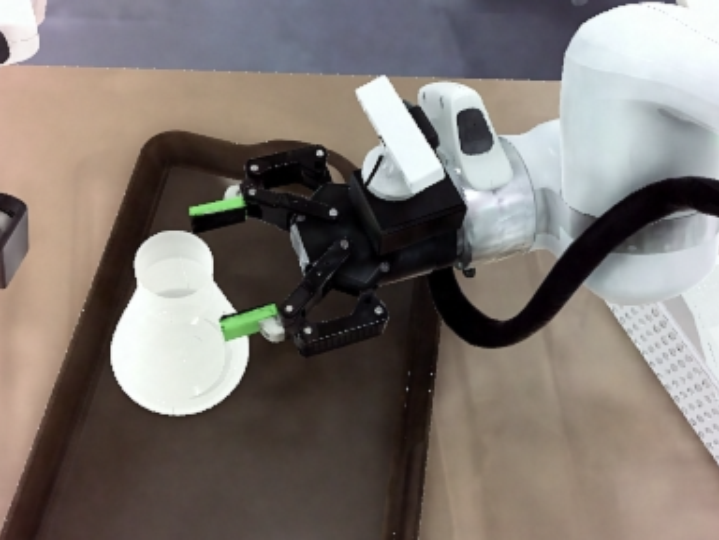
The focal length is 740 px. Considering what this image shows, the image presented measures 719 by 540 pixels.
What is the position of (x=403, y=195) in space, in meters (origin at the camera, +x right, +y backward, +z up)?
(0.028, -0.464, 0.047)

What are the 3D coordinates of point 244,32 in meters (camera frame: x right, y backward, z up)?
(-0.303, -1.955, 0.625)

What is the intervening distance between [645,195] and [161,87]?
50.2cm

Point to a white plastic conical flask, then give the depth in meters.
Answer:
(156, 345), 0.505 meters

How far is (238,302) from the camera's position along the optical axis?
2.088 feet

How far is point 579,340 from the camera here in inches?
27.12

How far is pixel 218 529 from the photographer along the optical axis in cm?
55.4

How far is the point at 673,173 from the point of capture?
15.94 inches

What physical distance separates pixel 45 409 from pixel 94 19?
1.584 m

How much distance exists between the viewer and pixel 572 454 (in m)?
0.637

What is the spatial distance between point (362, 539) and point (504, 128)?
1.469ft

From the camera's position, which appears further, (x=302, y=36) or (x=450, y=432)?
(x=302, y=36)

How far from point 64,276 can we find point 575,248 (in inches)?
16.66

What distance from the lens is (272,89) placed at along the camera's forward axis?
75.4 centimetres

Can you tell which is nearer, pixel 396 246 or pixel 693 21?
pixel 693 21

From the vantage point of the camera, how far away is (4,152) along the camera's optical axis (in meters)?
0.667

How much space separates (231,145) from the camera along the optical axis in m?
0.682
